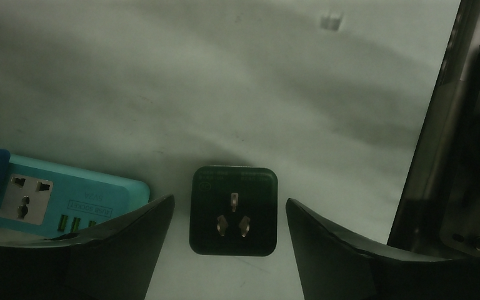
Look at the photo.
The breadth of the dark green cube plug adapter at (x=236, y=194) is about 5.6 cm.
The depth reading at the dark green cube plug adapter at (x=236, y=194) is 12.1 cm.
